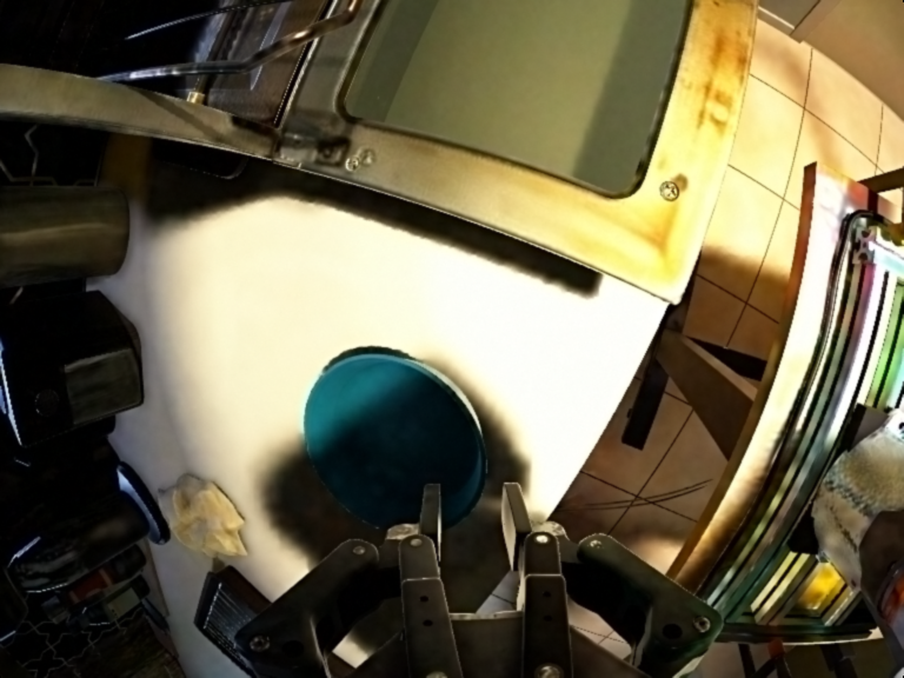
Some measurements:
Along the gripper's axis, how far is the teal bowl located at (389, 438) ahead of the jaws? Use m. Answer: about 0.085 m
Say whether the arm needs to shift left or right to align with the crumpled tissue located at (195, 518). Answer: left
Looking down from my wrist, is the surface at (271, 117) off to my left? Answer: yep
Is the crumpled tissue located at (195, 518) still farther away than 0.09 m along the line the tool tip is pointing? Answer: yep
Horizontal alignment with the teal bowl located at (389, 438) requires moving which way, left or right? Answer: left
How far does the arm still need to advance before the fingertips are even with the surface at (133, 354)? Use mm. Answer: about 171 mm
